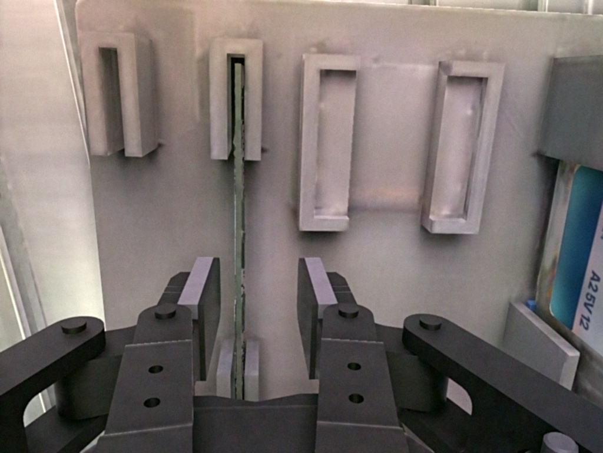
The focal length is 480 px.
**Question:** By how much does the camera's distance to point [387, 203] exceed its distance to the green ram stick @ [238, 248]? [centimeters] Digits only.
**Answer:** 3

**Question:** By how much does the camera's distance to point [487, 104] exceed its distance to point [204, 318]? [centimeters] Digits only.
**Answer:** 4

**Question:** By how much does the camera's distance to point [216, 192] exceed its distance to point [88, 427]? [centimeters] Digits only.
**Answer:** 7

